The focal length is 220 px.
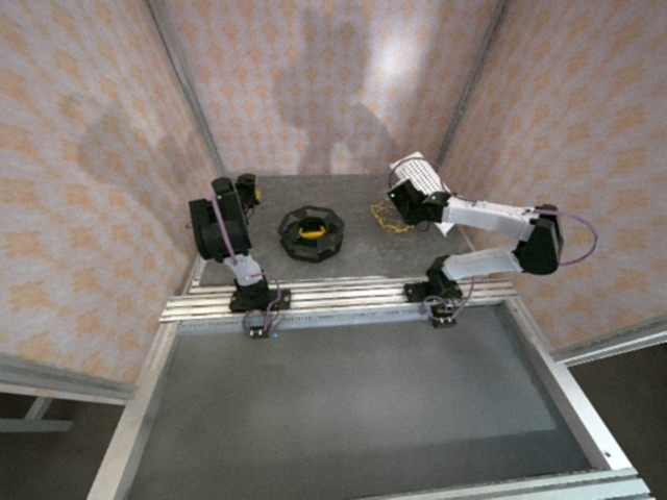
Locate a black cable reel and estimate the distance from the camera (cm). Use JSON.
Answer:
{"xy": [312, 223], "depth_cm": 95.6}

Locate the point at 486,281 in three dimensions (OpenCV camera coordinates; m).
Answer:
(0.585, 0.122, 0.841)

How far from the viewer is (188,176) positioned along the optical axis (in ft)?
2.944

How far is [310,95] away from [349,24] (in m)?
0.273

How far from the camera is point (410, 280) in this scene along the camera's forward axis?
84.6cm

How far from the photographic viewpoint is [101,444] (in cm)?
107.9

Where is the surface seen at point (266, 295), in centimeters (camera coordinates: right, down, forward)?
(-21.5, 14.5, 70.2)

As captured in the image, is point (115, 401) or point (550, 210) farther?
point (115, 401)

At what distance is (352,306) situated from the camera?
760mm

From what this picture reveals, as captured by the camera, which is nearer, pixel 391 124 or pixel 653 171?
pixel 653 171

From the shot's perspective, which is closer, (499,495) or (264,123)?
(499,495)

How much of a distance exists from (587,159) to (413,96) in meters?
0.696

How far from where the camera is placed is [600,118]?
1.817 feet

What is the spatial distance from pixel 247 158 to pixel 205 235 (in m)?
0.918

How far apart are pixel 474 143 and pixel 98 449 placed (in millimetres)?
2291

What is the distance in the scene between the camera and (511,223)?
47.4 centimetres

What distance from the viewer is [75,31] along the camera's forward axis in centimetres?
49.2

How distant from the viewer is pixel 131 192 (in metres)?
0.620
